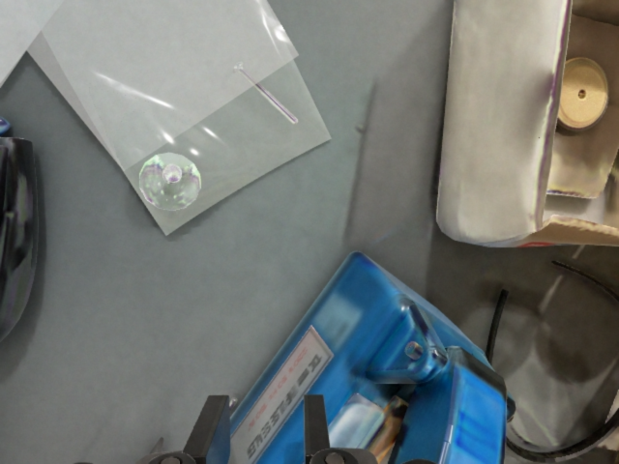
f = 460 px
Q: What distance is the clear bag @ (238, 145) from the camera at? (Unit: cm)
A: 25
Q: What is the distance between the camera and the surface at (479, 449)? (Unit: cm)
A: 16
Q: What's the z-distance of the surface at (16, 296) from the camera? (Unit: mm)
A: 219
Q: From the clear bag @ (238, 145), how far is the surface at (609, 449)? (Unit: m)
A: 0.35
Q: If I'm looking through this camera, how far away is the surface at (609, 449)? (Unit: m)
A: 0.34
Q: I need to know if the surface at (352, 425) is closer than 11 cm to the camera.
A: no
